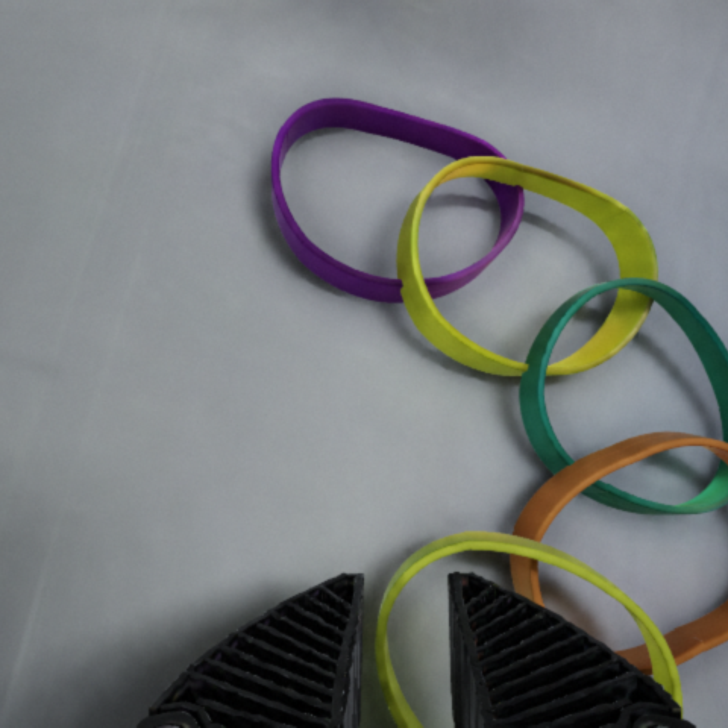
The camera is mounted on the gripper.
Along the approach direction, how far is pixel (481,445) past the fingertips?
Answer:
roughly 57 mm
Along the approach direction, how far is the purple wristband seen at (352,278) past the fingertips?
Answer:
roughly 55 mm
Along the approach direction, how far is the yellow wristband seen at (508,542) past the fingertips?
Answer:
roughly 21 mm
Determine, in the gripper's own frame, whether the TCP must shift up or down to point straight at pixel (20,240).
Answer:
up
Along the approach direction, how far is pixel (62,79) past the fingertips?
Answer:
roughly 72 mm
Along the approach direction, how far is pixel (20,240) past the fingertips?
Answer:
roughly 48 mm
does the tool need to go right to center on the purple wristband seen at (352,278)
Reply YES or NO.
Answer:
NO
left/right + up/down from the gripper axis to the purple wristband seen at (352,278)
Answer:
13 mm left; 67 mm up
